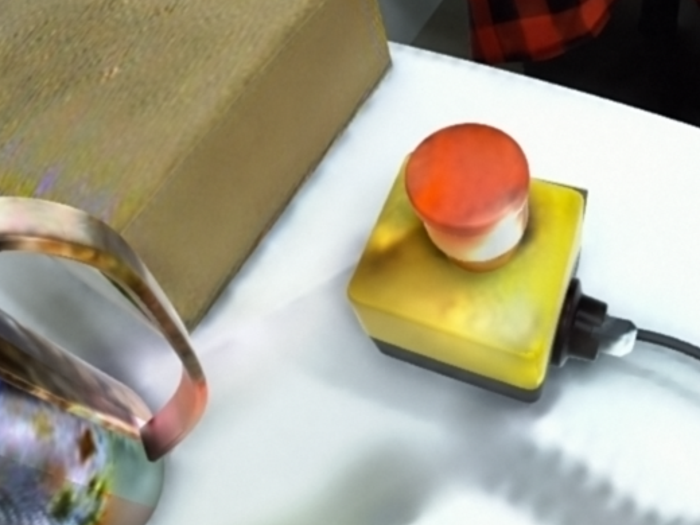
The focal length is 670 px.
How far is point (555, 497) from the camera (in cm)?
23.0
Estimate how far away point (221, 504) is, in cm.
25.8
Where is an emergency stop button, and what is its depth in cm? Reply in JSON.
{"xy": [461, 228], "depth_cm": 19.2}
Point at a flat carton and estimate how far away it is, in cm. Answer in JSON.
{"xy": [191, 41], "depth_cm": 31.0}
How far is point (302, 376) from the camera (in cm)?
28.4
